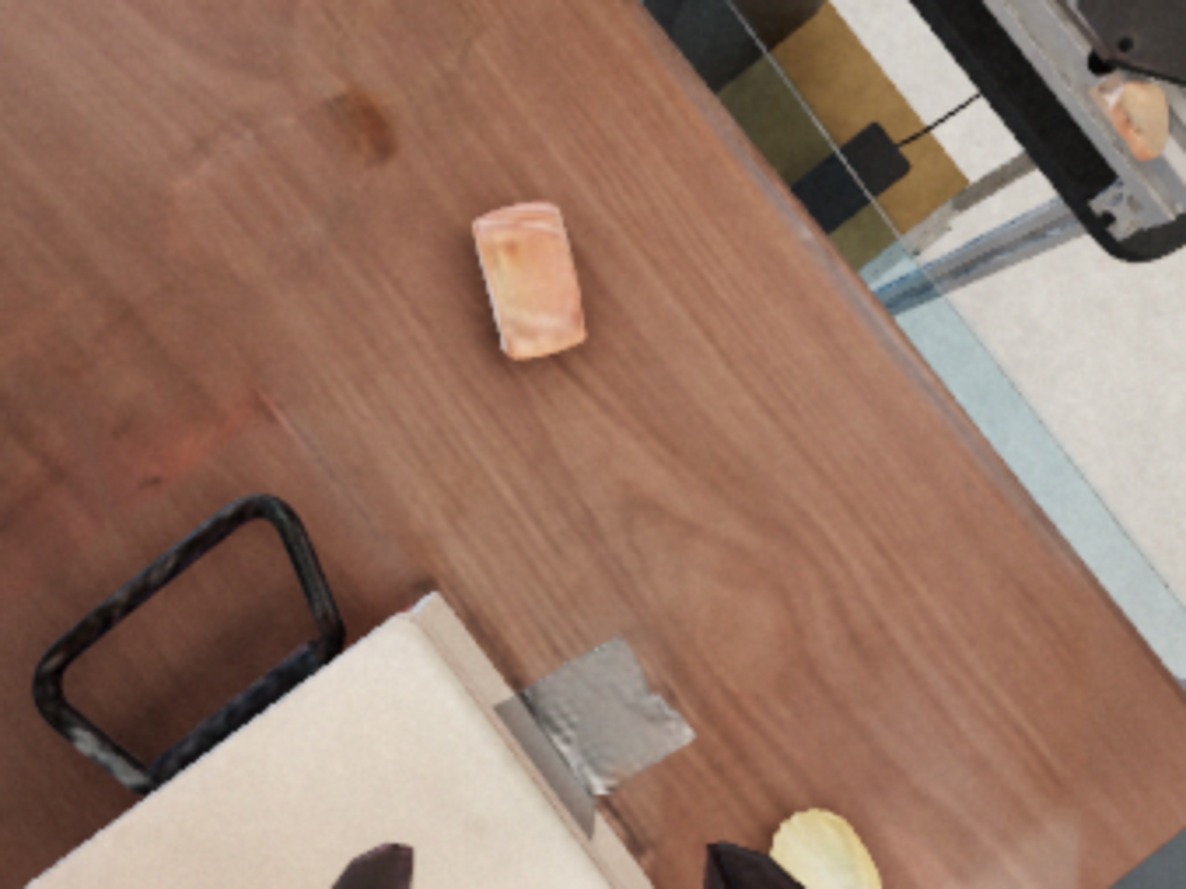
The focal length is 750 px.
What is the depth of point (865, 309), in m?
0.27
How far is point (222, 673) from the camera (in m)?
0.27
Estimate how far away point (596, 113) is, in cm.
26.9
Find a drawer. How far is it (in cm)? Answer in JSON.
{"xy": [264, 509], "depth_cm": 23.0}
